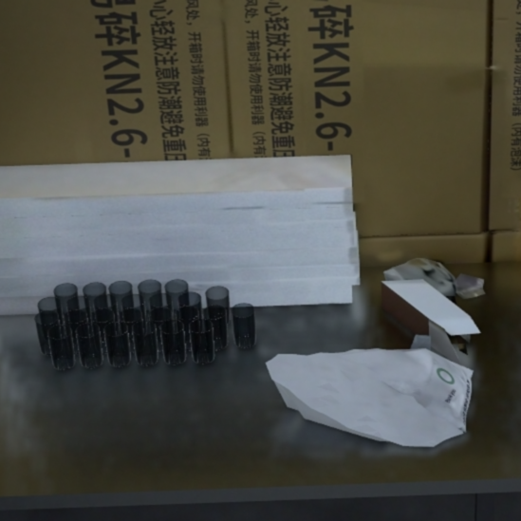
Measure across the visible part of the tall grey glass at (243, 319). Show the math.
Actual span ≈ 11.1 cm
Edges: (242, 302), (245, 348)
Span in pixels = √((245 - 242)² + (348 - 302)²) = 46 px
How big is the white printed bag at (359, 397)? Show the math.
Actual span ≈ 43.7 cm
Edges: (282, 397), (470, 397)
Span in pixels = 470 - 282 = 188 px
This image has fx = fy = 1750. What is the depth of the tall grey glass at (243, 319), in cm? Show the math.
Depth = focal length × actual span / span in pixels = 1750 × 11.1 / 46 = 422.3 cm
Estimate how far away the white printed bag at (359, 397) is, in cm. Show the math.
Depth = focal length × actual span / span in pixels = 1750 × 43.7 / 188 = 406.8 cm
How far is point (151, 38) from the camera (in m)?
4.141
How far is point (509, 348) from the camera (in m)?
4.265
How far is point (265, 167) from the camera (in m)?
4.315
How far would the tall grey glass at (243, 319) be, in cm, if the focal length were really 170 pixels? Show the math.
Depth = focal length × actual span / span in pixels = 170 × 11.1 / 46 = 41.0 cm
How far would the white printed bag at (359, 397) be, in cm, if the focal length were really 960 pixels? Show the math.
Depth = focal length × actual span / span in pixels = 960 × 43.7 / 188 = 223.1 cm
